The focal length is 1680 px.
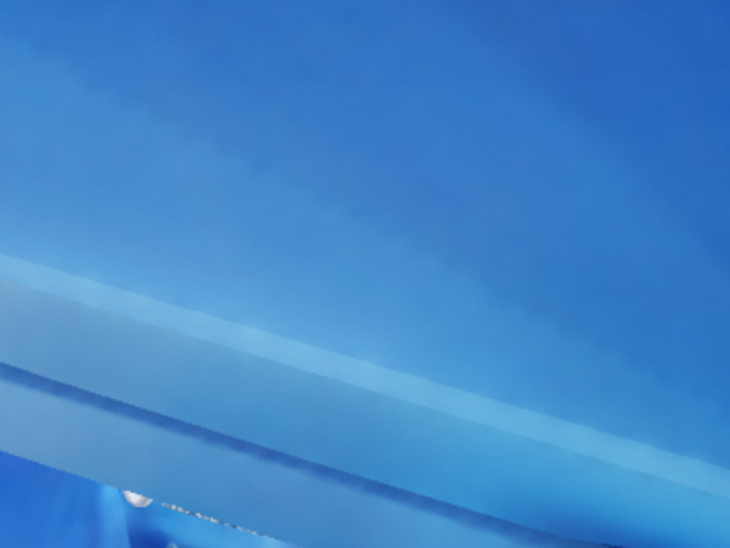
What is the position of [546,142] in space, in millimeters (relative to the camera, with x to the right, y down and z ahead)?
(10, -7, 96)

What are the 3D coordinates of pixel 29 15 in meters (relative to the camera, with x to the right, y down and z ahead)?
(-0.021, -0.016, 0.104)

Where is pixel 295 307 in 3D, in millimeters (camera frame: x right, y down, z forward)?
(-4, 2, 86)

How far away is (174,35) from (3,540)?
0.287 feet

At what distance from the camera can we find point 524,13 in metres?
0.10

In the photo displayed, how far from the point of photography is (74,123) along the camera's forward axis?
0.316ft

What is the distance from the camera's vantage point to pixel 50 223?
3.56 inches

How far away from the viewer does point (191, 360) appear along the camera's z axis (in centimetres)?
8.7

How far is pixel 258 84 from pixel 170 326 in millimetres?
20

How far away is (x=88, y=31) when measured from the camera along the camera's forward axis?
0.10 metres

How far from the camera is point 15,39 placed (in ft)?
0.34

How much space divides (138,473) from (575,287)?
2.9cm

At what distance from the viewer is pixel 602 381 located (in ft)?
0.27

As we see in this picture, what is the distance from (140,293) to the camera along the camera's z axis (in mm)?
87

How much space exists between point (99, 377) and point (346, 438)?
1.5cm

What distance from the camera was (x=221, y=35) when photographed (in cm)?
10.3
